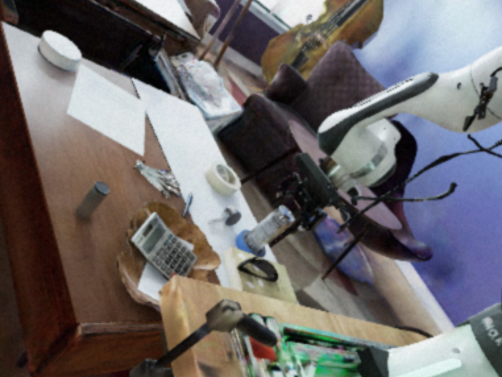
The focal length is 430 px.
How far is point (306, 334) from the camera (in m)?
0.47
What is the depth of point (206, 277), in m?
0.93
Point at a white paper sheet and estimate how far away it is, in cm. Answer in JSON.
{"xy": [103, 116], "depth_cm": 114.0}
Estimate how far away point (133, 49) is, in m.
1.75
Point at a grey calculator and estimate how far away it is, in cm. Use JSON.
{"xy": [158, 253], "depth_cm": 88.8}
